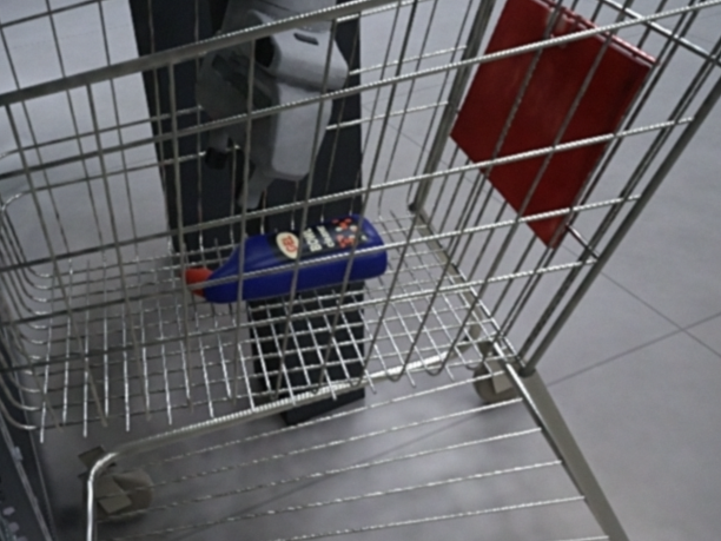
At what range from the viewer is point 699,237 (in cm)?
167.9

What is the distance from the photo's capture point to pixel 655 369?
135.5cm

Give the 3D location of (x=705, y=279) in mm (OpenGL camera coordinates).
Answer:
(652, -18, -1559)

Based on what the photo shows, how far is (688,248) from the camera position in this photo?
1.648 meters

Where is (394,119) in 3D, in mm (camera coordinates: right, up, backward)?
(90, 419, -2186)

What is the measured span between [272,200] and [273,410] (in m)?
0.303

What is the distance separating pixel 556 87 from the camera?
2.316ft

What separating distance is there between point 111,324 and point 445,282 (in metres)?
0.656

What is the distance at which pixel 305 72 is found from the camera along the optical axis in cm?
59.4

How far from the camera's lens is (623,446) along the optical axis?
1.218 m

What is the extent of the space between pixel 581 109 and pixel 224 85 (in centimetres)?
30.7

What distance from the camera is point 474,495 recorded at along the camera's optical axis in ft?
3.740

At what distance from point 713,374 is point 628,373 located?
13.4 centimetres

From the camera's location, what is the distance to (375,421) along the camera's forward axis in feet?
4.125

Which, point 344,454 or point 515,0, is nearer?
point 515,0

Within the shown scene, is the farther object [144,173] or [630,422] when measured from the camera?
[144,173]

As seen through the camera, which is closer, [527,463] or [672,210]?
[527,463]

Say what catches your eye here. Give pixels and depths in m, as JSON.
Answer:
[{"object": "silver wire shopping cart", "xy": [535, 97], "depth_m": 0.734}]
